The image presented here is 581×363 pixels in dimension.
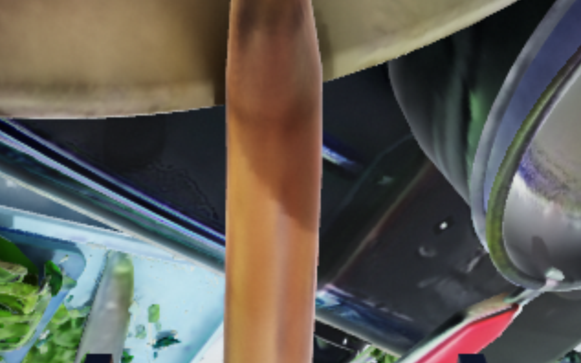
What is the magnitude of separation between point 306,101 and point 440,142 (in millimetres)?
134

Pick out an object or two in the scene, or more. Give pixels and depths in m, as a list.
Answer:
- spatula (264,171): 0.140 m

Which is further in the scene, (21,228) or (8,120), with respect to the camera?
(21,228)

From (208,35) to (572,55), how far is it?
0.323 ft

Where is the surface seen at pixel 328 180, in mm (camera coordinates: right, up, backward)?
(15, 0, -333)

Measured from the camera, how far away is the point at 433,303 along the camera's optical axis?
0.432 metres

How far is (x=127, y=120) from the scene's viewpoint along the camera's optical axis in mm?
267

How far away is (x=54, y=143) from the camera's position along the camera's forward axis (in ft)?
0.853

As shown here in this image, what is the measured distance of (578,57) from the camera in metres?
0.200

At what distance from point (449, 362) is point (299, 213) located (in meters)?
0.185

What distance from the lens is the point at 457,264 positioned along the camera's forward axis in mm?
418

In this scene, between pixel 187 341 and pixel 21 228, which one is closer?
pixel 21 228

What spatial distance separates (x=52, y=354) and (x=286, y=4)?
405 mm

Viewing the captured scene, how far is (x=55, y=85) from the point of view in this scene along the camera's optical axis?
13.2 cm

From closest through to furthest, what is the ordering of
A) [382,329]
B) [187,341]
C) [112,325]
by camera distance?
[382,329] < [112,325] < [187,341]

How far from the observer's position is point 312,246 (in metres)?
0.154

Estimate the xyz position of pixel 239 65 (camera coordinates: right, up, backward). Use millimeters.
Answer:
(-8, 18, -133)

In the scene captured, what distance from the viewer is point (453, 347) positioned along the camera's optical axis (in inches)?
11.97
